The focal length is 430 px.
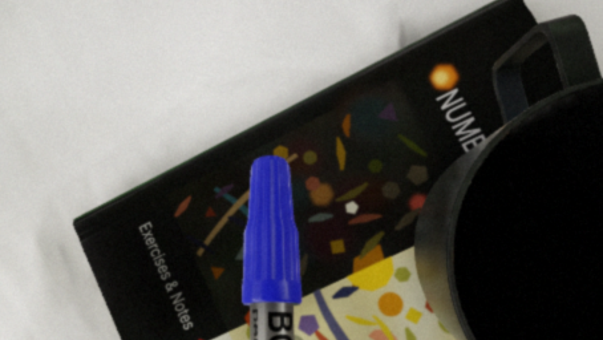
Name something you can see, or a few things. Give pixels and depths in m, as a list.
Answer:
- pen (268,254): 0.134 m

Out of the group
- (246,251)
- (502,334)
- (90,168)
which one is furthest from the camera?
(90,168)

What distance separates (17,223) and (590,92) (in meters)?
0.319

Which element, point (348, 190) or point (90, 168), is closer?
point (348, 190)

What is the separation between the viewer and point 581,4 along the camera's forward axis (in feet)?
0.926

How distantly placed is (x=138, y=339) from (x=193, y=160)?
4.30 inches

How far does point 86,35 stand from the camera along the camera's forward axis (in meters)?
0.289

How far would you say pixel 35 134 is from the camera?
280mm

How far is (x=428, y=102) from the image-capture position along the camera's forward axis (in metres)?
0.248

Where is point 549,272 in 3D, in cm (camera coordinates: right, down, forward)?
(12.2, 5.3, 23.2)

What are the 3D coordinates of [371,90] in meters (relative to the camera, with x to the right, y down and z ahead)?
(0.036, -0.043, 0.250)

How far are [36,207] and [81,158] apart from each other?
0.152 feet

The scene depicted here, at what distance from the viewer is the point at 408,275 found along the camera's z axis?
0.774 feet

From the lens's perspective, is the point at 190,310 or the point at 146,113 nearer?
the point at 190,310

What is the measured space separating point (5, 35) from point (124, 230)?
0.176m

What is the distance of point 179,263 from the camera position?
0.784 feet

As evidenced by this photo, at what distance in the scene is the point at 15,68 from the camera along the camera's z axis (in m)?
0.287

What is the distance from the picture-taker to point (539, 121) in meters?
0.202
